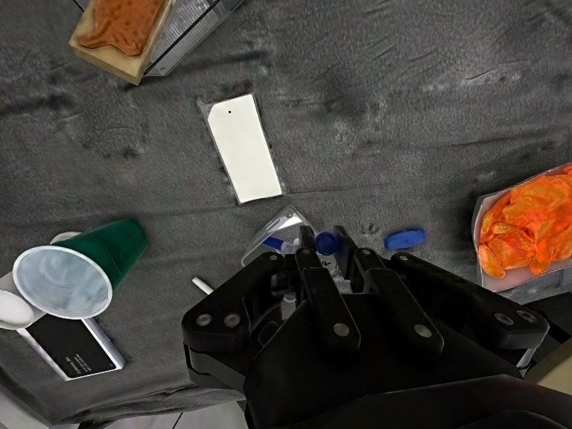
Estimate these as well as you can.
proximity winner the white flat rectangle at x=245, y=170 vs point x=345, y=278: point x=345, y=278
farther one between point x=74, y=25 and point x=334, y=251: point x=74, y=25
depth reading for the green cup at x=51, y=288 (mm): 277
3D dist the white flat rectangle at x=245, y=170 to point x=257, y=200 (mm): 51
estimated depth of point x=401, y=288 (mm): 91
